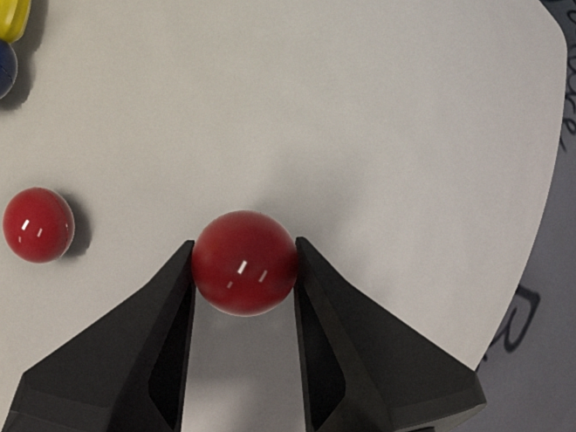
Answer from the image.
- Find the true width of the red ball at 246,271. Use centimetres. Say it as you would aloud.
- three centimetres
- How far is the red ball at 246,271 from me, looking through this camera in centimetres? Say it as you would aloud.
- nine centimetres
